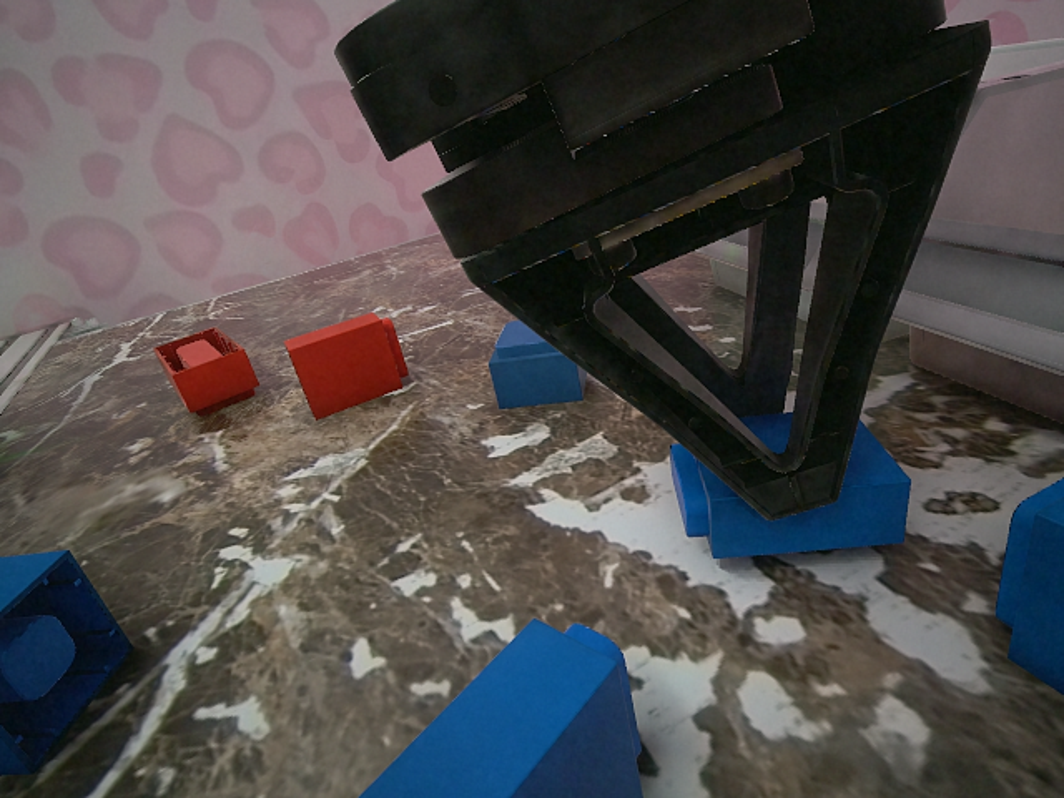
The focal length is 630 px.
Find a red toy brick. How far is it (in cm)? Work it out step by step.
Position in the image: (349, 369)
Edge pixels: (299, 381), (400, 344)
Size in pixels = sqrt((400 - 299)^2 + (381 - 344)^2) = 108 px
Actual size ≈ 4.3 cm
Depth = focal length * actual size / size in pixels = 630 * 4.3 / 108 = 25.1 cm
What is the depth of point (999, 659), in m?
0.109
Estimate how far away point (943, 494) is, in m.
0.148
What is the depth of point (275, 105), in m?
0.583
